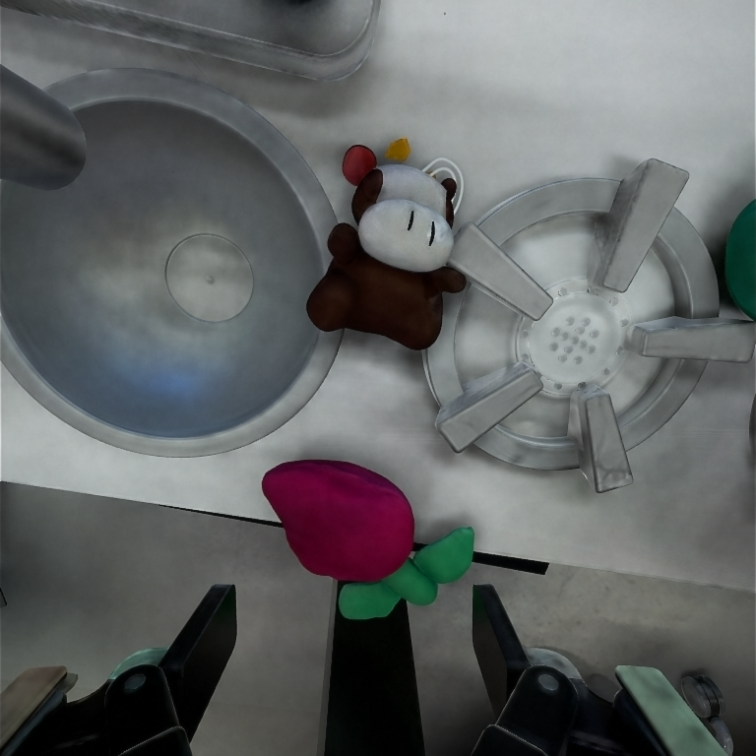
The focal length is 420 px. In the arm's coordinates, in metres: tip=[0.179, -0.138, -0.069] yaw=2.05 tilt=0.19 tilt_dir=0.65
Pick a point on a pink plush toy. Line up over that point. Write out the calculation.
Pink plush toy: pixel (346, 496)
Spot straight below the gripper: (356, 539)
Gap right in the picture ~ -0.005 m
Gap up in the picture ~ 0.019 m
Picture right, in the arm's axes = (cos(yaw), sin(yaw)) = (cos(2.05), sin(2.05)) = (-0.461, 0.887)
Picture up, in the arm's axes = (-sin(yaw), cos(yaw)) = (-0.887, -0.461)
Move = gap right * picture right + gap up * picture up = -0.005 * (-0.461, 0.887) + 0.019 * (-0.887, -0.461) = (-0.015, -0.013) m
New position = tip + move = (0.179, -0.138) + (-0.015, -0.013) = (0.164, -0.151) m
Distance to move = sqrt((-0.015)**2 + (-0.013)**2) = 0.01985 m
Lined up already (within 0.02 m)? 0.01985 < 0.02, so yes
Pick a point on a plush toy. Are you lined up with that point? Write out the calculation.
Plush toy: pixel (368, 265)
Spot straight below the gripper: (356, 539)
Gap right in the picture ~ 0.006 m
Gap up in the picture ~ 0.113 m
Picture right, in the arm's axes = (cos(yaw), sin(yaw)) = (cos(2.05), sin(2.05)) = (-0.461, 0.887)
Picture up, in the arm's axes = (-sin(yaw), cos(yaw)) = (-0.887, -0.461)
Move = gap right * picture right + gap up * picture up = 0.006 * (-0.461, 0.887) + 0.113 * (-0.887, -0.461) = (-0.103, -0.047) m
New position = tip + move = (0.179, -0.138) + (-0.103, -0.047) = (0.076, -0.185) m
Distance to move = sqrt((-0.103)**2 + (-0.047)**2) = 0.113 m
Lined up (within 0.02 m)? 0.113 >= 0.02, so no
